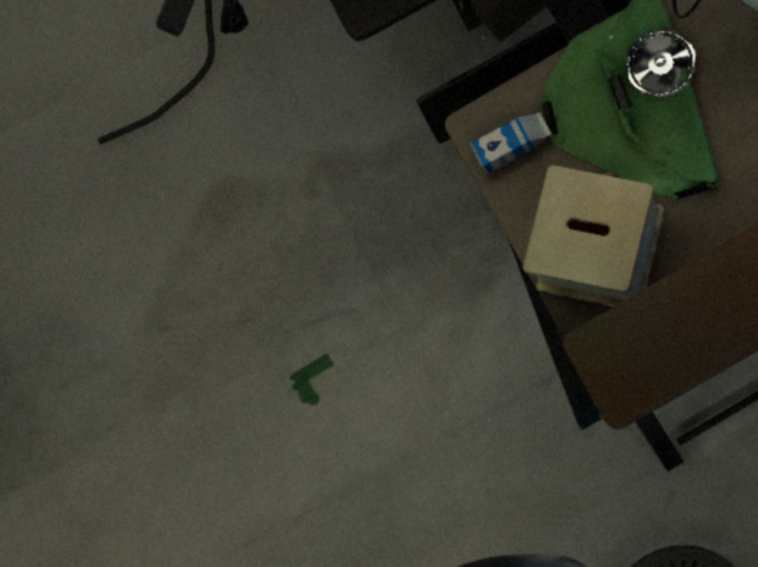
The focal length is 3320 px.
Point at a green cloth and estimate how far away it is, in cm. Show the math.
Location: (632, 147)
Edge pixels: (550, 132), (692, 87)
Size in the image = √((692 − 550)² + (132 − 87)²) = 149 px
True size ≈ 20.5 cm
Distance from the camera = focal length × true size / size in the image = 3320 × 20.5 / 149 = 456.8 cm
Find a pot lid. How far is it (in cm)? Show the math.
Location: (653, 77)
Edge pixels: (635, 88), (686, 38)
Size in the image = √((686 − 635)² + (88 − 38)²) = 71 px
True size ≈ 9.9 cm
Distance from the camera = focal length × true size / size in the image = 3320 × 9.9 / 71 = 462.9 cm
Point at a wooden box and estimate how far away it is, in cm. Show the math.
Location: (553, 252)
Edge pixels: (578, 299), (610, 172)
Size in the image = √((610 − 578)² + (299 − 172)²) = 131 px
True size ≈ 18.0 cm
Distance from the camera = focal length × true size / size in the image = 3320 × 18.0 / 131 = 456.2 cm
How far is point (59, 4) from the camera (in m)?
5.602
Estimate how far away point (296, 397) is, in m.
5.334
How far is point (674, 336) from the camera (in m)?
4.358
